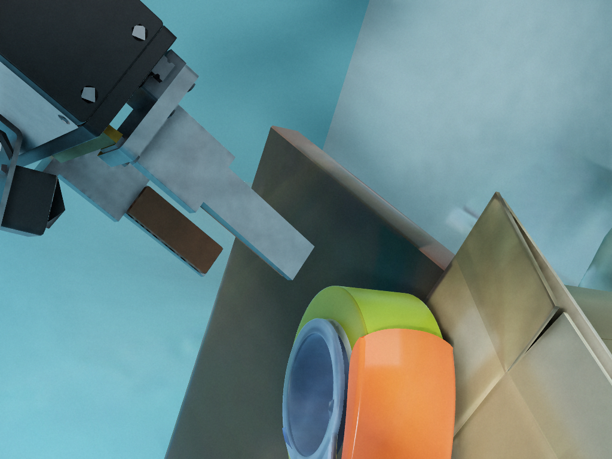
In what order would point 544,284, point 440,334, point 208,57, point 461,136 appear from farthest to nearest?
point 208,57 → point 461,136 → point 440,334 → point 544,284

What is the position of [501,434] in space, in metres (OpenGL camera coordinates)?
(0.093, -0.097, -0.428)

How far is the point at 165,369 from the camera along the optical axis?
3.847ft

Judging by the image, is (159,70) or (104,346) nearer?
(159,70)

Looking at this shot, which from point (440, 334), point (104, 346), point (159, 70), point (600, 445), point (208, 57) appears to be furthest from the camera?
point (208, 57)

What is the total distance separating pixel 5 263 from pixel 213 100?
83.3 cm

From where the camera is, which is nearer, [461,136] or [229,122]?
[461,136]

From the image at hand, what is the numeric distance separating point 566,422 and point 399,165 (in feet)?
5.017

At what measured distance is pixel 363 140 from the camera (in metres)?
2.045

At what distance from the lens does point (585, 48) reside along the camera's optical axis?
1488mm

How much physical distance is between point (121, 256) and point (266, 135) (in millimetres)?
732

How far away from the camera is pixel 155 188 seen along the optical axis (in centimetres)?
186.9

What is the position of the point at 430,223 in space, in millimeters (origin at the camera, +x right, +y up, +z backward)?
(245, 12, -1786)

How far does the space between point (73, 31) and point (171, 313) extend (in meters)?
1.082

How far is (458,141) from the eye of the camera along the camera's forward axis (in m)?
1.744

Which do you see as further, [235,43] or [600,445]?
[235,43]

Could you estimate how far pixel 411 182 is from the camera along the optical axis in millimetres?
1860

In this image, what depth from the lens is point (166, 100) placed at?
0.296m

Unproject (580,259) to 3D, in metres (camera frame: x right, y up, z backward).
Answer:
(0.435, -0.048, -1.432)

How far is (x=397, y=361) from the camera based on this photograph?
1.441 feet

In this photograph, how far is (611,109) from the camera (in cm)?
142.1

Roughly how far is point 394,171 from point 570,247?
545 mm

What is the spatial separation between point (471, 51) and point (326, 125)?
52.0 centimetres
